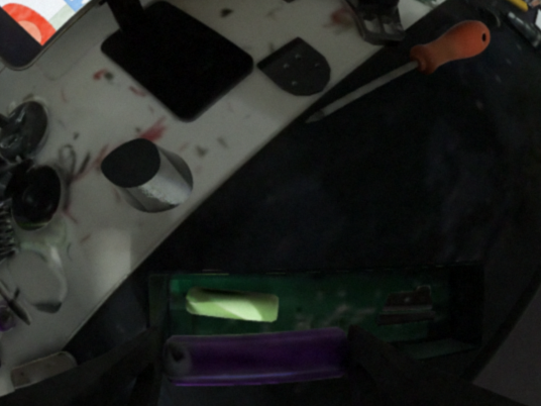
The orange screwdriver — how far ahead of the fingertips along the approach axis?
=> About 11.9cm.
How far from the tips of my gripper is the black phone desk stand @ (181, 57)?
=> About 18.3cm.
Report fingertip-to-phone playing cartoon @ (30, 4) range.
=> About 18.5cm.
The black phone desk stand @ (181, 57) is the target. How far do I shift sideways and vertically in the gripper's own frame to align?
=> 5.2cm left, then 12.3cm up.
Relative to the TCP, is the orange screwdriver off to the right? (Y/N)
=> Y.
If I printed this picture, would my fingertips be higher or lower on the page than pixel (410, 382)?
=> Higher.
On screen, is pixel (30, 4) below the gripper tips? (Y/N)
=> N.
